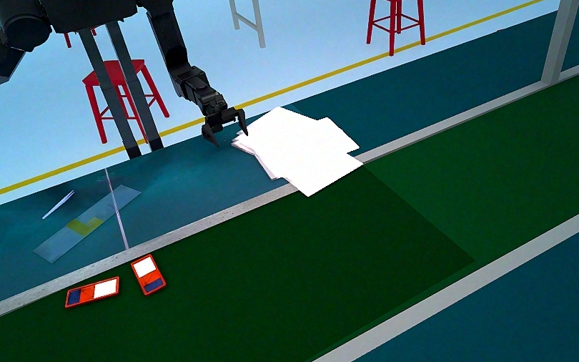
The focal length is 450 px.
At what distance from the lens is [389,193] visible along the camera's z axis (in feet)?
4.13

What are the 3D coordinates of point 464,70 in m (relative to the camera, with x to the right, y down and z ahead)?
(0.688, -0.434, 1.747)

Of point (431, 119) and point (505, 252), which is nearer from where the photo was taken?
point (505, 252)

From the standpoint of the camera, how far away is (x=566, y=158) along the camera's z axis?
128.1 centimetres

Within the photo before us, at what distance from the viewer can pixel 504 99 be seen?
155.0cm

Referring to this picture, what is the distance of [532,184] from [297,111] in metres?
0.81

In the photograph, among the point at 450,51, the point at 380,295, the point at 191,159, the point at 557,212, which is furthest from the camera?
the point at 450,51

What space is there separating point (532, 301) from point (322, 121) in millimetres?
873

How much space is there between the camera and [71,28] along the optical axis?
1.41m

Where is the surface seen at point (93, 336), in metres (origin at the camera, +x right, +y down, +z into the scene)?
(-0.432, 0.344, 1.017)

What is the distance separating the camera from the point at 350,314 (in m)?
0.98

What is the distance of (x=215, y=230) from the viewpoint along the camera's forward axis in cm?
123.1

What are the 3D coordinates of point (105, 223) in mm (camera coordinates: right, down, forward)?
(-523, 121, 1299)

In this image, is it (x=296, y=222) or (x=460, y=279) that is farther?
(x=296, y=222)

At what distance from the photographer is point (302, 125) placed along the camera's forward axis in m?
1.56

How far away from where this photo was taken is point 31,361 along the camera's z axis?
0.99m

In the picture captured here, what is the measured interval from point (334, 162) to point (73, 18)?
917mm

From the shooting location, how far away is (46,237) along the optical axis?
1.28 metres

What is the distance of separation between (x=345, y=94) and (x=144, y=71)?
1779mm

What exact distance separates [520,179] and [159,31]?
124.9 centimetres

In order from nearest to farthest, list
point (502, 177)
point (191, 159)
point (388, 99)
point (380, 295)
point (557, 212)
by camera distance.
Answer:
1. point (380, 295)
2. point (557, 212)
3. point (502, 177)
4. point (191, 159)
5. point (388, 99)

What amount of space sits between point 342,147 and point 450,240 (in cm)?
47.7

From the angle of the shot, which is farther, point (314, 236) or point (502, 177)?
point (502, 177)
